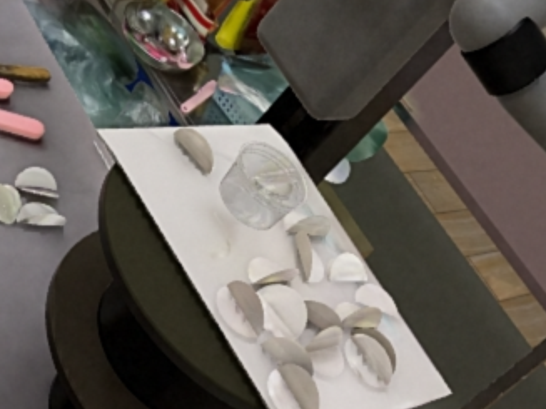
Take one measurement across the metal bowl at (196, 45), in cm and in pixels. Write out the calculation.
Real size ~ 18.3 cm
Edges: (127, 3), (190, 66)
Apparent size = sqrt((190 - 127)**2 + (66 - 3)**2) = 89 px
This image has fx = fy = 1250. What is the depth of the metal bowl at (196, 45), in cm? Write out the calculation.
Depth = focal length * real size / apparent size = 1250 * 18.3 / 89 = 257.0 cm
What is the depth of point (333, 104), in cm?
159.2
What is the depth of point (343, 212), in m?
2.392
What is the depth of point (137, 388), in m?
1.084
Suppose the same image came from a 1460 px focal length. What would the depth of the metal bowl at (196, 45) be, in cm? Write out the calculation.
Depth = focal length * real size / apparent size = 1460 * 18.3 / 89 = 300.2 cm
